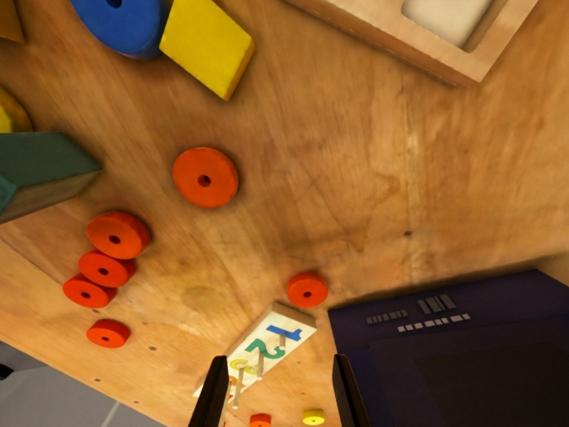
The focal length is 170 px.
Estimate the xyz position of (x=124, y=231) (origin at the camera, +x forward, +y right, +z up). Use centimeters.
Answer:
(12.2, -11.3, -1.3)

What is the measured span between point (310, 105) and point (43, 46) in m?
0.136

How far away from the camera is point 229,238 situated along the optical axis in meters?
0.137

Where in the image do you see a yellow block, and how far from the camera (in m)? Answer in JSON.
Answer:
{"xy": [203, 35], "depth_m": 0.075}

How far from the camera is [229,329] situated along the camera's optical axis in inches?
7.53

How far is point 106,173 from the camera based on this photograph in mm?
113

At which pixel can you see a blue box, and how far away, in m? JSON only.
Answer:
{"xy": [536, 297], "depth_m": 0.136}

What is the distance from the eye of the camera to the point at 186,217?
128 mm

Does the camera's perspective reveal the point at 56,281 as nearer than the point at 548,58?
No

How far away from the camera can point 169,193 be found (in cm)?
12.0

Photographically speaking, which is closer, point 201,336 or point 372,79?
point 372,79

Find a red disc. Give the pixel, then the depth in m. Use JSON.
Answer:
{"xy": [93, 259], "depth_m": 0.133}

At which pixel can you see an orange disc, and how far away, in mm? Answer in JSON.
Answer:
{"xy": [302, 294], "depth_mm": 152}

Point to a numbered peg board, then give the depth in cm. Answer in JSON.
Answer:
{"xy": [247, 356], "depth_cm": 19.5}

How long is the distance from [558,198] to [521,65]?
104 millimetres

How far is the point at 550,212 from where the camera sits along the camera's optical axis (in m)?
0.129

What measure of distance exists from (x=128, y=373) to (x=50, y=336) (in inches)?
4.03

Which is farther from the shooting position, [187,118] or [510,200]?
[510,200]

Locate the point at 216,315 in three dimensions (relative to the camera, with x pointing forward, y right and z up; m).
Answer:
(0.180, -0.071, -0.105)

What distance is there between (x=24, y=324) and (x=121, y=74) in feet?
0.944

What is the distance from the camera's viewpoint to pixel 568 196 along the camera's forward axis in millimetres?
123

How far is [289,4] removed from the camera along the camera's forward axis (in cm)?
7.9
